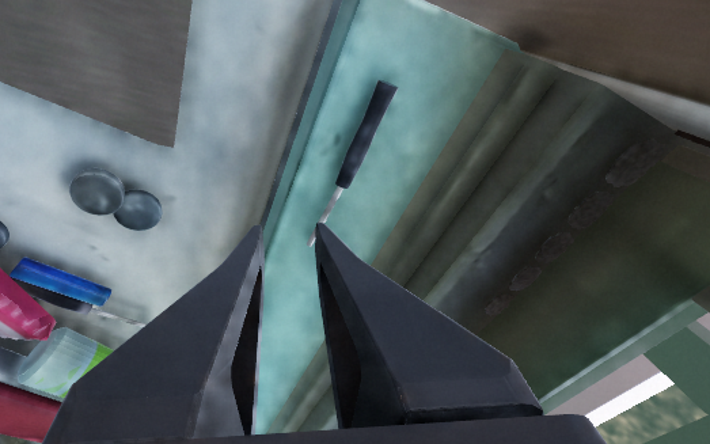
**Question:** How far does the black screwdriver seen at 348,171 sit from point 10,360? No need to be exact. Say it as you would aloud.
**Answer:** eight inches

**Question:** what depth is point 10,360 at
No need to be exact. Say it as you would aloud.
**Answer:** six inches

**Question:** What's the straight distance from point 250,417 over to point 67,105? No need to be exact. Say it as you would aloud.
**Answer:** five inches

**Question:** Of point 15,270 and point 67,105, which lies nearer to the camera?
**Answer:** point 67,105

